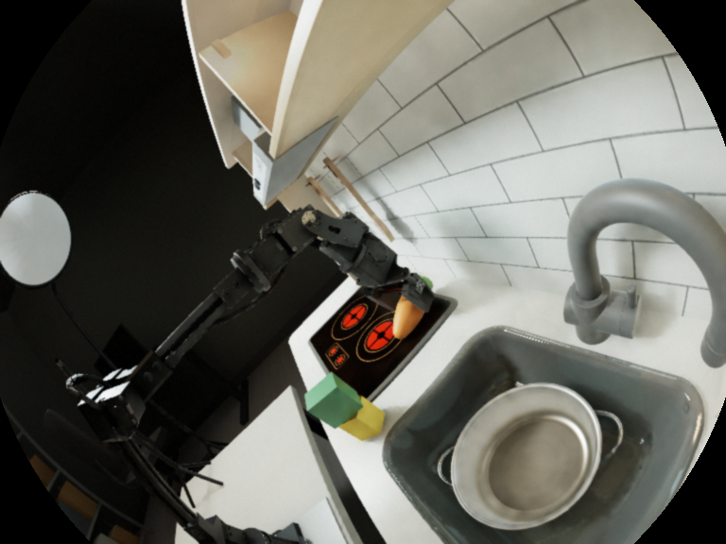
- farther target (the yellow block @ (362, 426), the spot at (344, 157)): spot at (344, 157)
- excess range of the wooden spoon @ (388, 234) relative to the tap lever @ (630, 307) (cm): 25.3
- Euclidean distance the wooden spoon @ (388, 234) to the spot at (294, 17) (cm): 30.0
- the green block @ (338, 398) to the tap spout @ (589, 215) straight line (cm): 23.0
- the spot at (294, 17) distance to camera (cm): 17.2
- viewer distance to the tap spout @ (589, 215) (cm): 9.4
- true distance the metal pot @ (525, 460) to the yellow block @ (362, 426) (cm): 16.1
